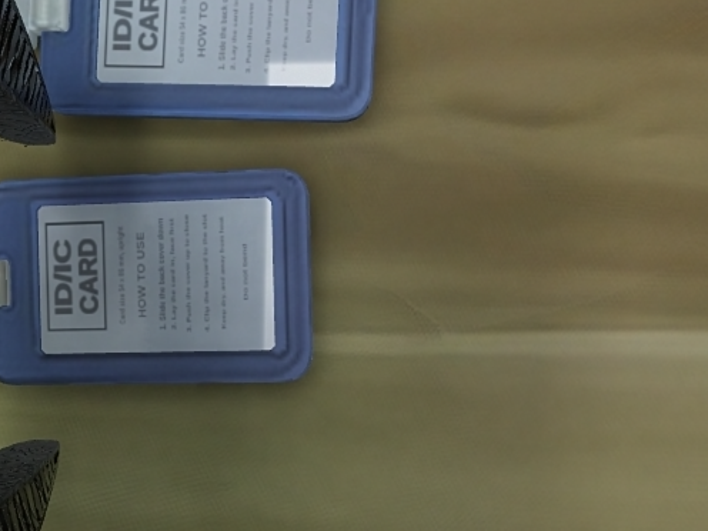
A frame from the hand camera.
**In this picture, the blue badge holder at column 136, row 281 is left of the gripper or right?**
Right.

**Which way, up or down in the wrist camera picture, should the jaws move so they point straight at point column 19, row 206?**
Up.

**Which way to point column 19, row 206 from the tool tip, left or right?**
Left.

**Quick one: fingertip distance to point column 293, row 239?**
About 73 mm.

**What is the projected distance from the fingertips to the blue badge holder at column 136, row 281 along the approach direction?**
About 15 mm.

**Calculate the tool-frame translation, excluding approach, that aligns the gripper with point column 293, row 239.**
69 mm right, 17 mm up.

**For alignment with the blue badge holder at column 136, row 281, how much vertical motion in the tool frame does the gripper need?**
4 mm up.

